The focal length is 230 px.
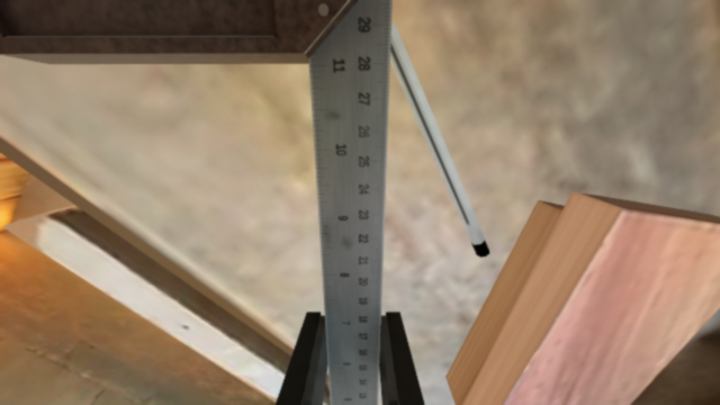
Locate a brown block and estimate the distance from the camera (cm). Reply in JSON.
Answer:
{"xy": [534, 226], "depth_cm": 13.5}

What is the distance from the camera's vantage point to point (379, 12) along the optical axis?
0.07 metres

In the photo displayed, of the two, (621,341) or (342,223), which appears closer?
(342,223)

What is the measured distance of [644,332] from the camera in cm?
11.6

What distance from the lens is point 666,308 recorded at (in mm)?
110

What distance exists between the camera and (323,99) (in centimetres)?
7.4

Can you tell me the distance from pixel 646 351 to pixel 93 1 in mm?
265

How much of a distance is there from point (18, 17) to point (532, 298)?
22.2 cm

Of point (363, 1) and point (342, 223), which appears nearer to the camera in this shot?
point (363, 1)

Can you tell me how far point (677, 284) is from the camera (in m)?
0.10

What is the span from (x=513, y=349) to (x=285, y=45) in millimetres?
179

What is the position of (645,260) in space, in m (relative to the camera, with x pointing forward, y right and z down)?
(0.100, 0.123, 0.025)

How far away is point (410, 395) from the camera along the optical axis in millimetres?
75

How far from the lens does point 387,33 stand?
0.225ft

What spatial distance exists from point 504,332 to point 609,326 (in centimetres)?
4.7

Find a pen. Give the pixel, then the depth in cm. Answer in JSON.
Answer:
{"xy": [433, 143], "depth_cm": 11.6}

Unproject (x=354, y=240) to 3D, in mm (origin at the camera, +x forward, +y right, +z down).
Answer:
(91, -2, 15)

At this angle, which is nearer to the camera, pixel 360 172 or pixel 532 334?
pixel 360 172

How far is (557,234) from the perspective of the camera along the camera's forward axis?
0.12 meters
